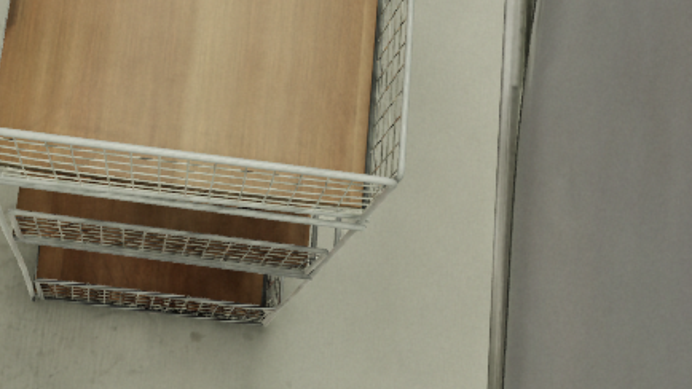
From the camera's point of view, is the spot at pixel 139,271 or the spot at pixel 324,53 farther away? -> the spot at pixel 139,271
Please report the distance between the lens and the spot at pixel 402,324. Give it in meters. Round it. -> roughly 1.01 m
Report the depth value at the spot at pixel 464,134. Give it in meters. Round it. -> roughly 1.07 m
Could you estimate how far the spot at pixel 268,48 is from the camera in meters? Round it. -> roughly 0.60 m
